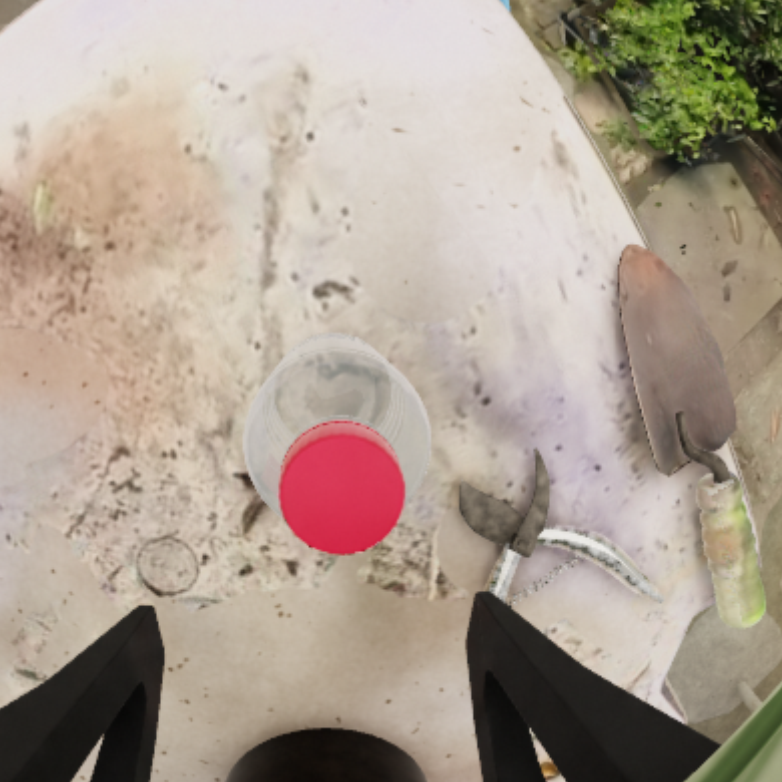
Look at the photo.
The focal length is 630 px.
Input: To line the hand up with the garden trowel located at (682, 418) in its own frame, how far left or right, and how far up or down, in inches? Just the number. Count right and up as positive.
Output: [+9, -2]
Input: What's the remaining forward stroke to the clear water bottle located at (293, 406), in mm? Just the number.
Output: 80
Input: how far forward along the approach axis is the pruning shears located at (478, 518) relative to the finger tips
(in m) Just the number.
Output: 0.21
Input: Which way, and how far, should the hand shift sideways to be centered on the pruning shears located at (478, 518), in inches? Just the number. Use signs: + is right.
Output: +4
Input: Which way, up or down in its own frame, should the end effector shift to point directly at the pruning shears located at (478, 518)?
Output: down
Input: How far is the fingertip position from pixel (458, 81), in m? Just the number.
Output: 0.31
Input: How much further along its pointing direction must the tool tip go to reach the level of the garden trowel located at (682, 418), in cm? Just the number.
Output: 22
